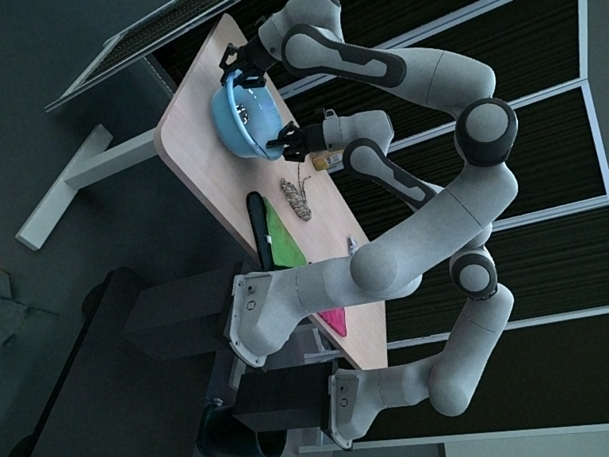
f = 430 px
Please tell me the depth of the spot at <86, 456> as seen from the camera. Roughly is fine.
Answer: 115 centimetres
Does the spot at <395, 212> sit beyond the 490 centimetres mark from the camera? Return a boolean.
Answer: false
Which is closer to where the photo was taken from, the spot at <286, 307> or the spot at <197, 455>?
Answer: the spot at <286, 307>
